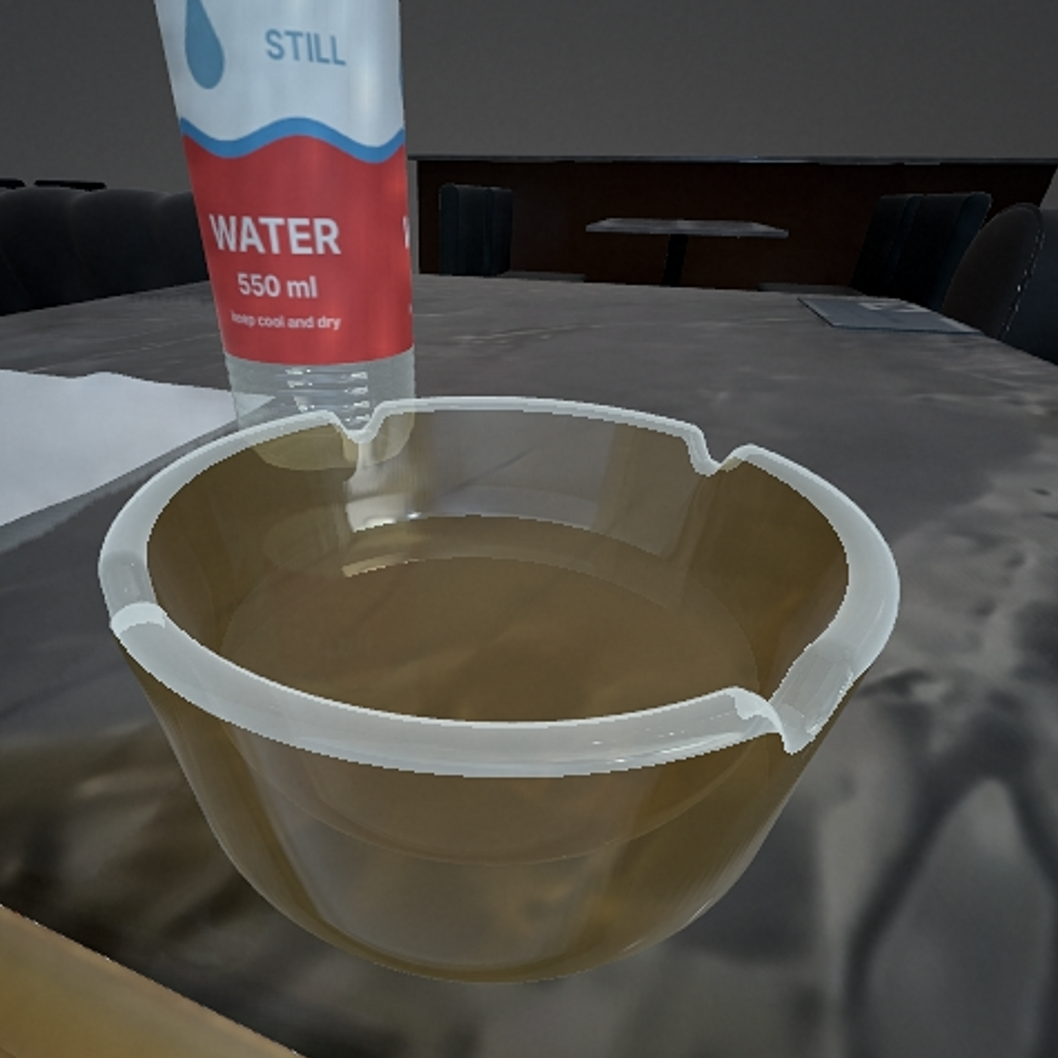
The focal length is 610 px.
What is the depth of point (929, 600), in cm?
14.6
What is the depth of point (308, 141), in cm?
15.2
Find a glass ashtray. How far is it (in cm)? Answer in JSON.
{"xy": [390, 736], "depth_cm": 4.9}
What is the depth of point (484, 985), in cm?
7.3
